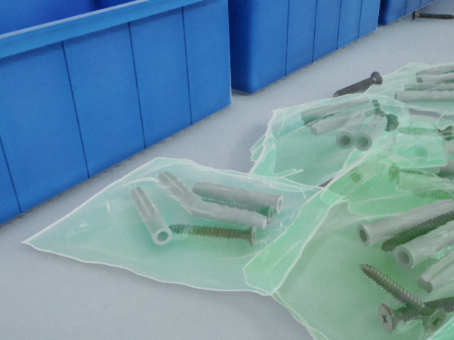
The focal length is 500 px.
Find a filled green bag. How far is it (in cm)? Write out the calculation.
Position in the image: (348, 124)
Edges: (249, 157), (413, 123)
Apparent size = √((413 − 249)² + (157 − 123)²) = 167 px
Actual size ≈ 5.7 cm
Depth = focal length × actual size ÷ apparent size = 500 × 5.7 ÷ 167 = 17.1 cm
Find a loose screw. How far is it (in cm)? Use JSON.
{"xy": [377, 77], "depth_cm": 24.4}
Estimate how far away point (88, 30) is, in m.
0.155
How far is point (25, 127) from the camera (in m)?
0.154
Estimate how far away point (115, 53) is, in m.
0.172
